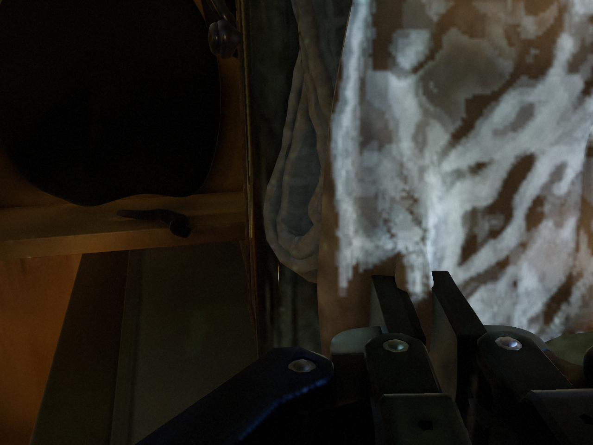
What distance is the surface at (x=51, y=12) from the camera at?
approximately 49.3 cm
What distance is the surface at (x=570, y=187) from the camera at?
approximately 22.1 cm
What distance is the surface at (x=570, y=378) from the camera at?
approximately 12.2 cm
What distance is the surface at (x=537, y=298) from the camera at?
approximately 22.9 cm
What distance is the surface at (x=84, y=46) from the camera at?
approximately 50.7 cm
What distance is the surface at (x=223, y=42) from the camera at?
approximately 34.1 cm
